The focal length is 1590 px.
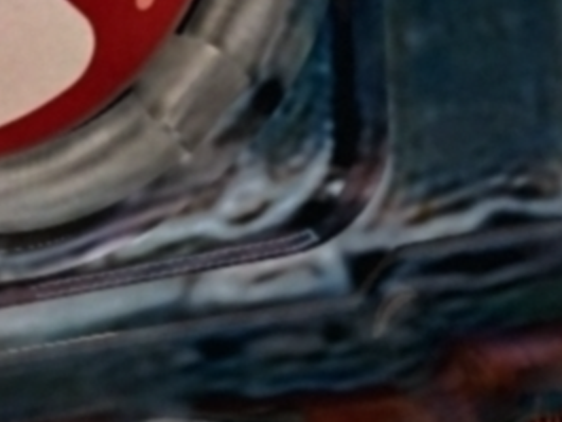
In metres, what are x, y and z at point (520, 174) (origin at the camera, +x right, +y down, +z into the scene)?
(0.028, -0.004, 0.185)

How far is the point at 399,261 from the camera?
0.19 meters

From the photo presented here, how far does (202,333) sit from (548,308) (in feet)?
0.14

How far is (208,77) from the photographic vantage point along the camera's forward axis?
0.20 metres

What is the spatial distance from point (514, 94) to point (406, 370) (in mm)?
35

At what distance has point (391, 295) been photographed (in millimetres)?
188

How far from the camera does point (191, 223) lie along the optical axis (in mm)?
206

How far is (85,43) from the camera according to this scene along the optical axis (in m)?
0.20

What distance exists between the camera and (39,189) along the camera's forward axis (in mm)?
209

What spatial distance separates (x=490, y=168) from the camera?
18.7cm

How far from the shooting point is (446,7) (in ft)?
0.65

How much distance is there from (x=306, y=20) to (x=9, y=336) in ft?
0.19

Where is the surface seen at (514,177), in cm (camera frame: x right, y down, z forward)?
(2.7, -0.4, 18.6)

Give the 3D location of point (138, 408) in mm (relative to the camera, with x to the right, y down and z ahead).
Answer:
(-18, 25, 202)

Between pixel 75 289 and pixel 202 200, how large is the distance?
0.02 meters

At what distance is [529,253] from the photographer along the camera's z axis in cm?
18.2
